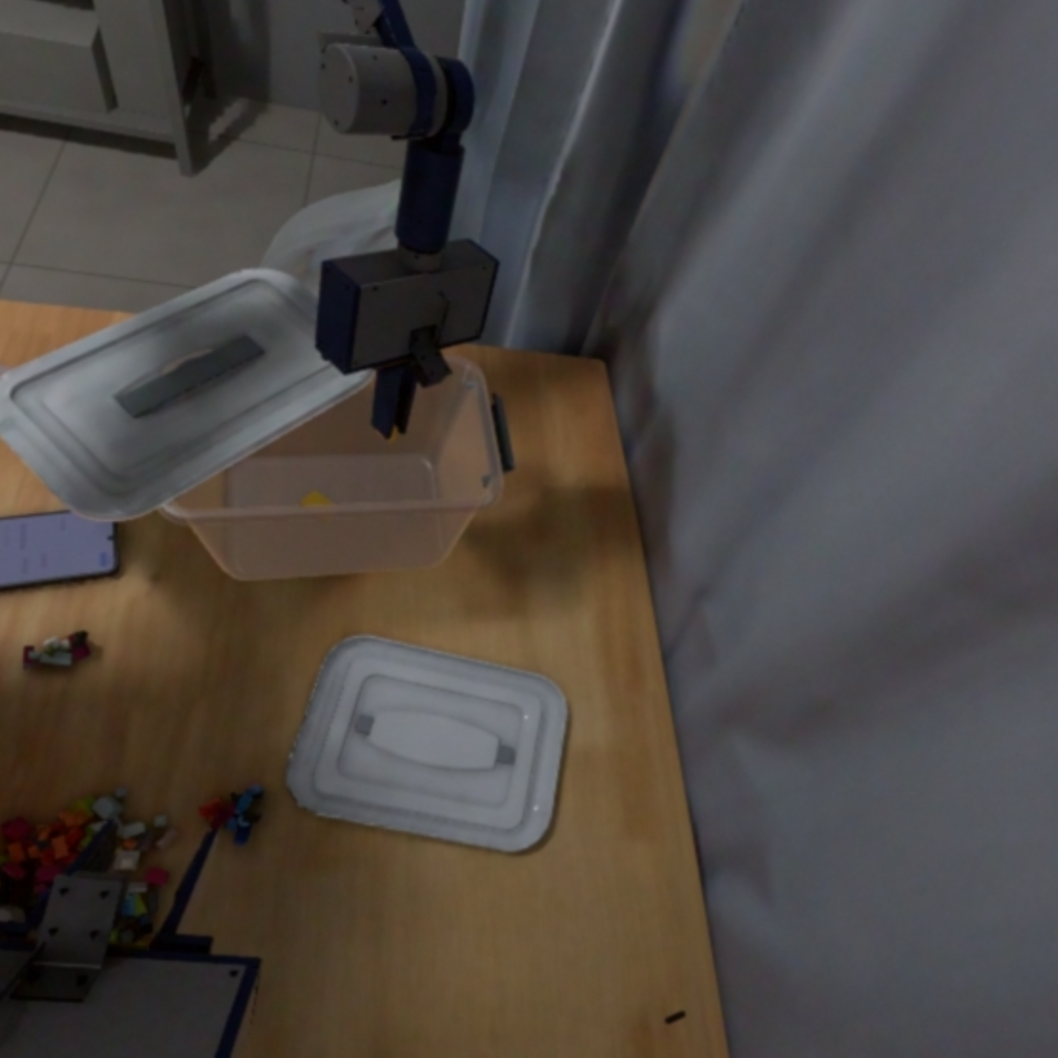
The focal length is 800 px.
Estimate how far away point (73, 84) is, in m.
1.944
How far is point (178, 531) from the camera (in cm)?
83.5
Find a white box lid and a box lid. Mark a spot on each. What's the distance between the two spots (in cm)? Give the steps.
White box lid: pixel (388, 703), depth ≈ 79.6 cm
Box lid: pixel (136, 417), depth ≈ 71.1 cm
Offset in the image plane ≈ 34.3 cm
Depth offset = 79.6 - 71.1 = 8.5 cm
Total distance = √(offset in the image plane² + depth offset²) = √(34.3² + 8.5²) = 35.3 cm
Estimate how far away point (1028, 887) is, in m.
0.360
